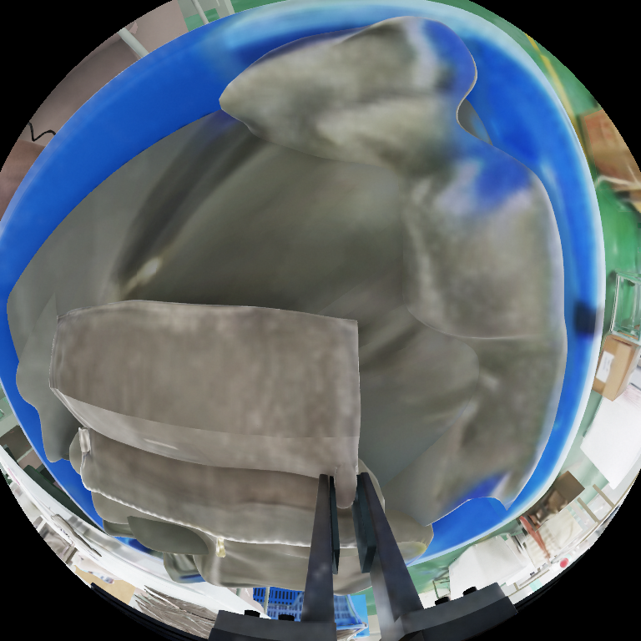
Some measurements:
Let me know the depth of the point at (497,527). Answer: 15.5cm
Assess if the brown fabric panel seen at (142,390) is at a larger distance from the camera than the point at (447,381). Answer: no
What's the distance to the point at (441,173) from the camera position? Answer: 10.5cm
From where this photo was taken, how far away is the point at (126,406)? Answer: 7.9cm
